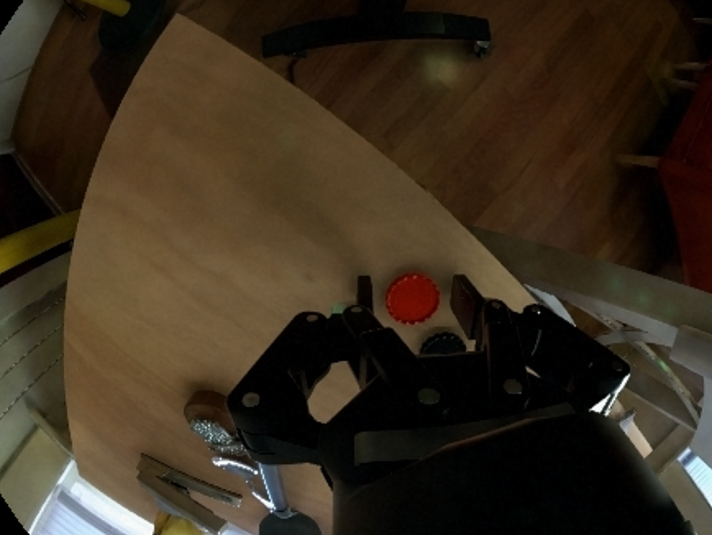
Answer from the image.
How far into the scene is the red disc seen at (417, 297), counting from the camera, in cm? 17.2 cm.
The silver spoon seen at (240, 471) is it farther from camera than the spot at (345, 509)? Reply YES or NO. YES.
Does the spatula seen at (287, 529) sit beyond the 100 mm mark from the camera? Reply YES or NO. YES.
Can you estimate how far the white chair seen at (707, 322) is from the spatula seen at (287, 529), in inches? 18.9 in.
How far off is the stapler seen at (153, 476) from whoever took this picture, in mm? 247 mm.
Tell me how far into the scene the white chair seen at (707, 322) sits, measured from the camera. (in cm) 8.8 cm.
